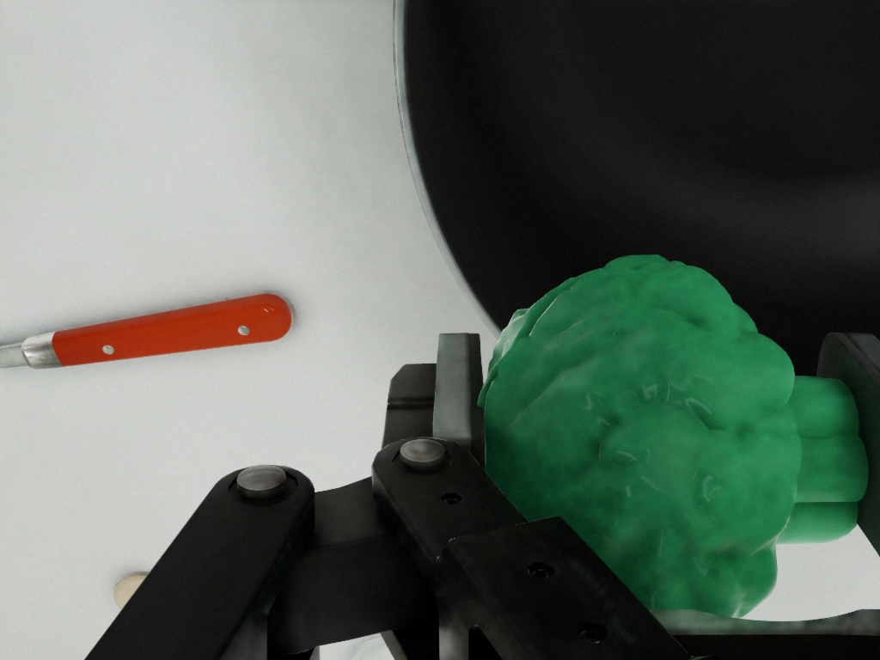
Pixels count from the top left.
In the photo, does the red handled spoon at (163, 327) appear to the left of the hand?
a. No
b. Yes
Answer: b
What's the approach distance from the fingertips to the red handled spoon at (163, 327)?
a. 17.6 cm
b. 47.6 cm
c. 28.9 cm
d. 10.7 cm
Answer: a
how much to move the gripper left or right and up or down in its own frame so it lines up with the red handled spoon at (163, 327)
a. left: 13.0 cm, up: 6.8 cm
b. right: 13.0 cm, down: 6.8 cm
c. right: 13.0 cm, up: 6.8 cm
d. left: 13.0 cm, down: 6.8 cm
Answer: d
